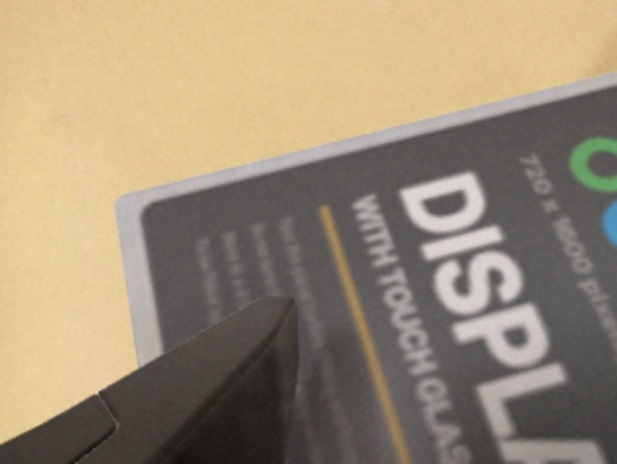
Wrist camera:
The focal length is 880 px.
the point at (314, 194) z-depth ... 6 in
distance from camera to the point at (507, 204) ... 5 in
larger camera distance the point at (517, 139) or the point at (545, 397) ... The point at (517, 139)
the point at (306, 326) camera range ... 5 in
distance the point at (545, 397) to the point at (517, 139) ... 2 in
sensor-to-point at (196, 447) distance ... 3 in
